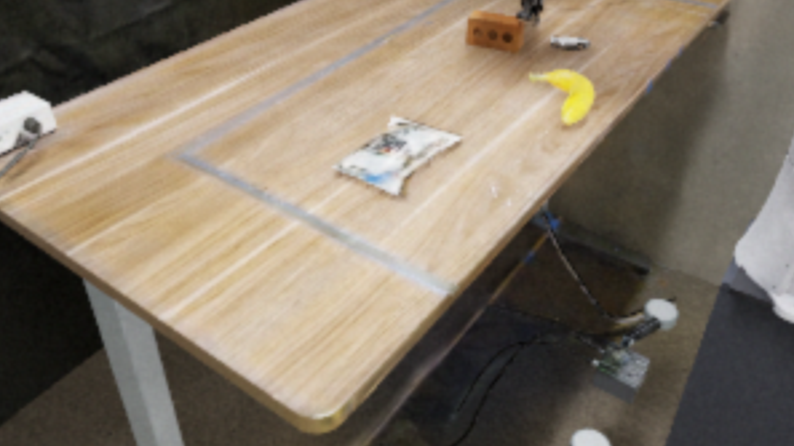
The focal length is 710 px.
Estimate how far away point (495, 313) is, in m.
1.945
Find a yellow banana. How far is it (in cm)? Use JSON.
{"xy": [578, 105], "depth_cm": 106.1}
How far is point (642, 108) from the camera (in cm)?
192.4
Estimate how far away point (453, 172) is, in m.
0.969
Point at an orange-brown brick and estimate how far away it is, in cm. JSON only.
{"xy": [511, 30], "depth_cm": 126.8}
